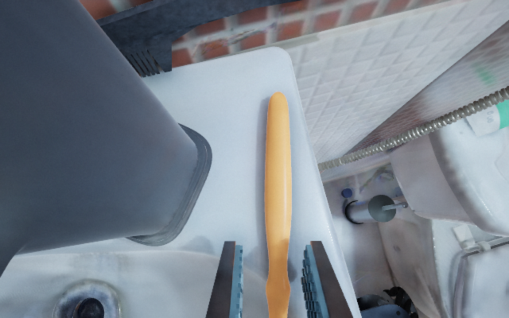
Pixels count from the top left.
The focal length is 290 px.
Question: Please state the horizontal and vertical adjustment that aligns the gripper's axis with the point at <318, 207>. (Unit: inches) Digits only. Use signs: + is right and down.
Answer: (1.0, -0.4)

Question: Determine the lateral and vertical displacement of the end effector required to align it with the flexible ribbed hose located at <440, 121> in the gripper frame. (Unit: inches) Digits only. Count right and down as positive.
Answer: (8.9, 0.7)

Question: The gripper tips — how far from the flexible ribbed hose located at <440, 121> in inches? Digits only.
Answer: 13.5

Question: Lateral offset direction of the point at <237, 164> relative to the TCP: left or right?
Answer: left

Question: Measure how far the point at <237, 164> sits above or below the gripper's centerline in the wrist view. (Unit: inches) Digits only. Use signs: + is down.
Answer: -1.1

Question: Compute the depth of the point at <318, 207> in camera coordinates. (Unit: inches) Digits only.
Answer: 5.9

